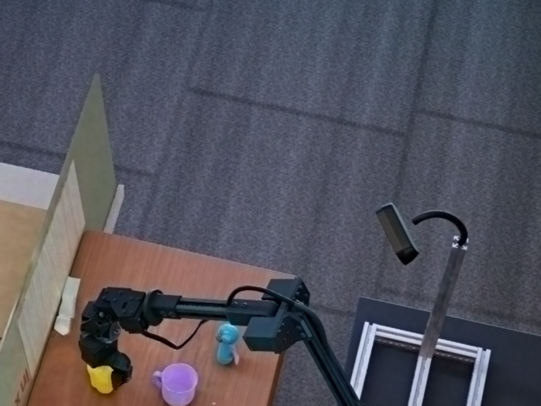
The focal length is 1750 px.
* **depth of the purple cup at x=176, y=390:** 2.6 metres
